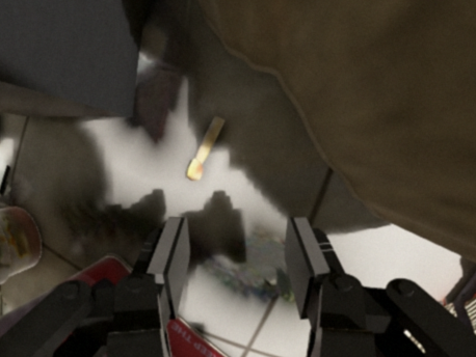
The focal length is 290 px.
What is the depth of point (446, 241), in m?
0.111
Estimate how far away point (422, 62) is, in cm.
6.2
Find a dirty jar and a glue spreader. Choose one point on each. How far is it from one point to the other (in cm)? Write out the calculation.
Dirty jar: at (17, 236), depth ≈ 22.4 cm
Glue spreader: at (201, 156), depth ≈ 23.0 cm
Gap across the image ≈ 20.4 cm
Depth gap = 23.0 - 22.4 = 0.6 cm
Distance = √(gap across the image² + depth gap²) = √(20.4² + 0.6²) = 20.4 cm
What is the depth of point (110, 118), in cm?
25.1
